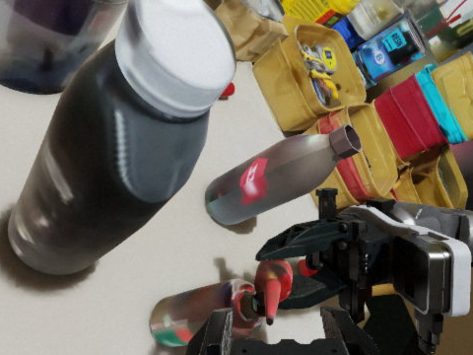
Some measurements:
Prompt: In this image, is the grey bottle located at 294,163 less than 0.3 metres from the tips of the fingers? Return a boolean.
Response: True

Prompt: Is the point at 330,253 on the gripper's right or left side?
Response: right

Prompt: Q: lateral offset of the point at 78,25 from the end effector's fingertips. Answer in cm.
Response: 14.9 left

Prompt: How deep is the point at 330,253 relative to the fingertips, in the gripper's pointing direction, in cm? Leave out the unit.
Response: 8.4

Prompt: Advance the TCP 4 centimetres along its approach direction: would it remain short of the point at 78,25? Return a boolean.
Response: True

